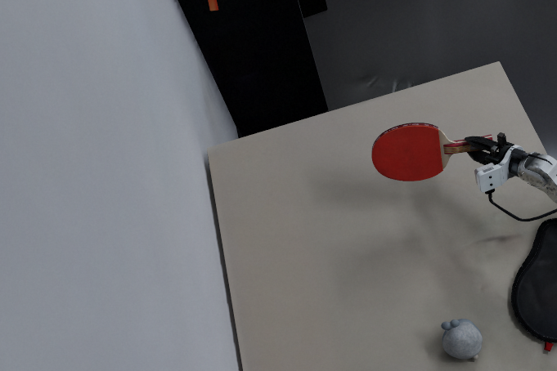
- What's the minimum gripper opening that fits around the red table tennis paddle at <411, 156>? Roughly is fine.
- 20 cm
